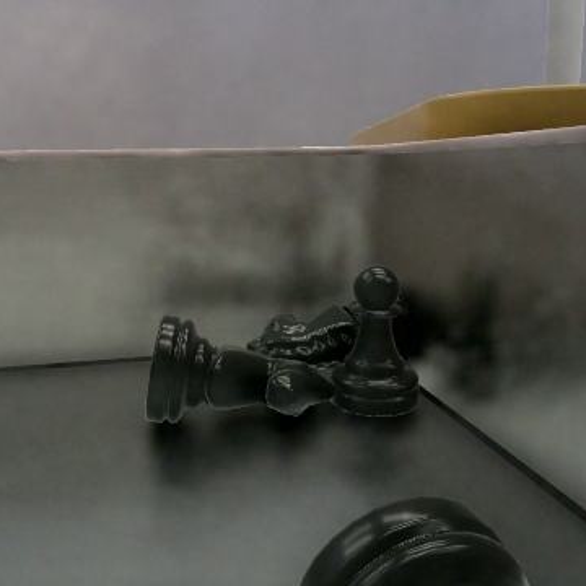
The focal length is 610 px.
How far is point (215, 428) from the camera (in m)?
0.100
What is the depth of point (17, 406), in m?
0.112
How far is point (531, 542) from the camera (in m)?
0.069
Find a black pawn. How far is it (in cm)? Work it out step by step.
Position in the image: (381, 381)
Edge pixels: (375, 265), (375, 416)
Apparent size = 416 - 265 = 151 px
Actual size: about 2.5 cm
Distance from the camera = focal length * actual size / apparent size = 610 * 2.5 / 151 = 10.1 cm
